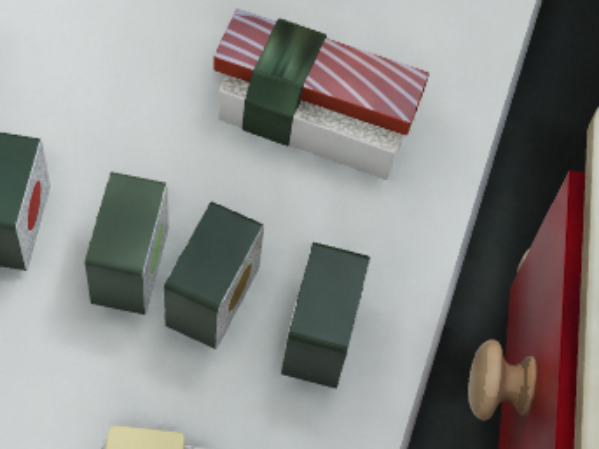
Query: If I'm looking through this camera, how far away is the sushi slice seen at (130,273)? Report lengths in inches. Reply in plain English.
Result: Roughly 17.6 inches.
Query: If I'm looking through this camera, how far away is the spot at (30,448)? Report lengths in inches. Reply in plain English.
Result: Roughly 17.9 inches.
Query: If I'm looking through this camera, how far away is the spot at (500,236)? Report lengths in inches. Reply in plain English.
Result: Roughly 20.2 inches.
